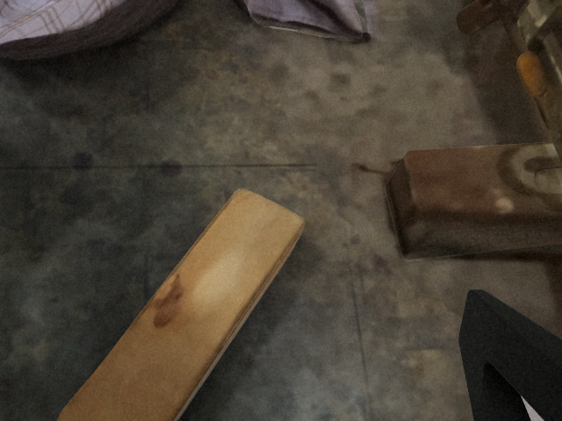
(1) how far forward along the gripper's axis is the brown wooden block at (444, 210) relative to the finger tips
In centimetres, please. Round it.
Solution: about 27cm
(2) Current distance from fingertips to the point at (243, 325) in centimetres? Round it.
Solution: about 31cm
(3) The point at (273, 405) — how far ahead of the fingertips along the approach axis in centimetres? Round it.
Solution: about 18cm
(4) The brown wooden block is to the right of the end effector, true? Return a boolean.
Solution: true
